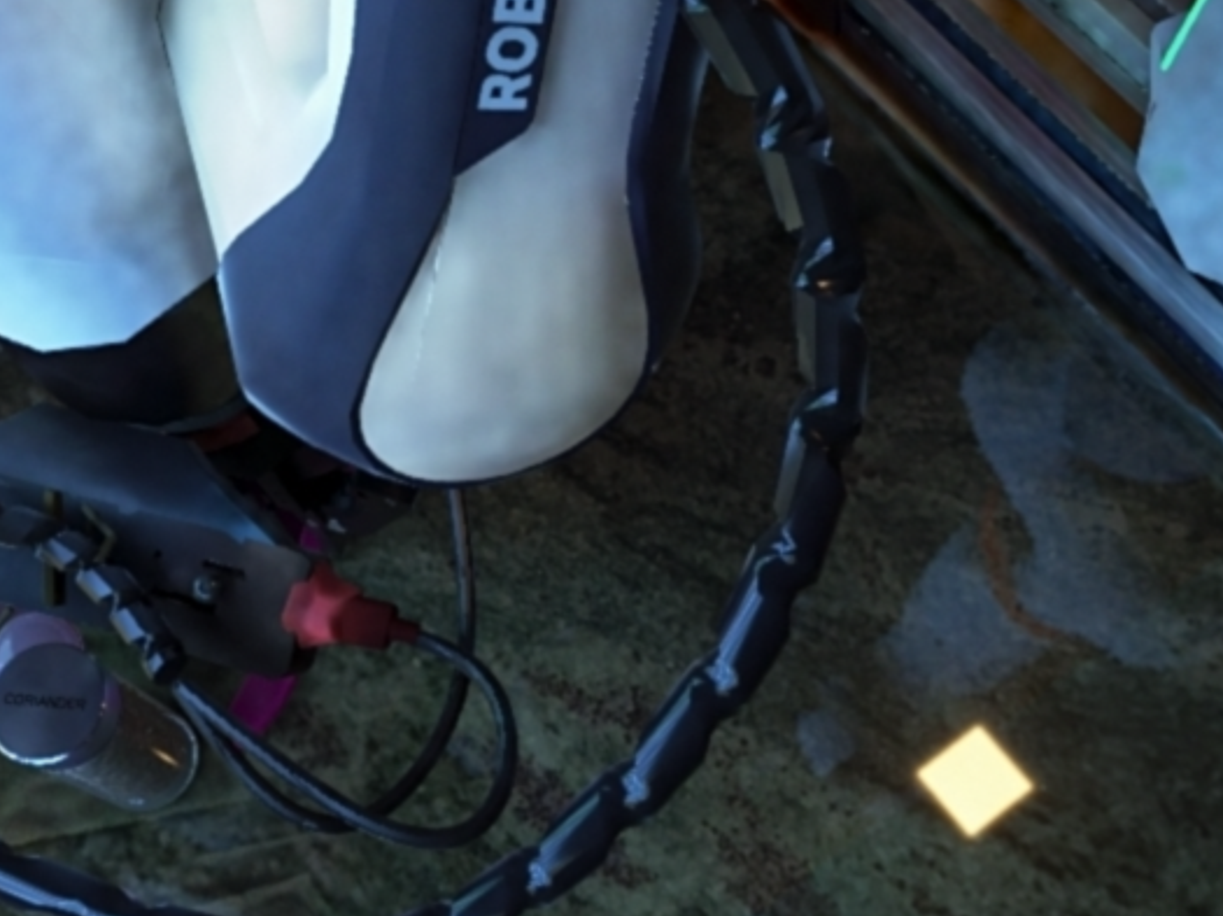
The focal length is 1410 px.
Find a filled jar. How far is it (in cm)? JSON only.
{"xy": [145, 777], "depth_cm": 53.1}
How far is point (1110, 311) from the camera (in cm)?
64.7
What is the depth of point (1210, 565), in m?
0.558
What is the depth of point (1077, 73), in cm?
68.6
